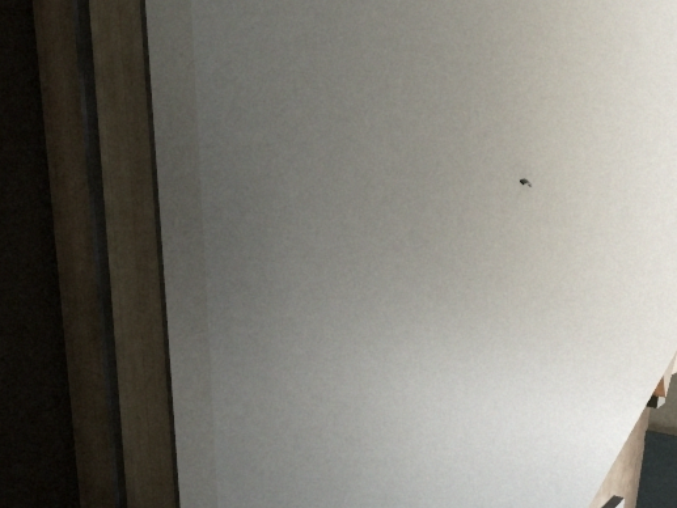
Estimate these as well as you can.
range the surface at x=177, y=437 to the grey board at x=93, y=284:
3.5 centimetres
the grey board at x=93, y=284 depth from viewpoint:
15.7 centimetres
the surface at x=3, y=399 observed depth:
15.4 centimetres
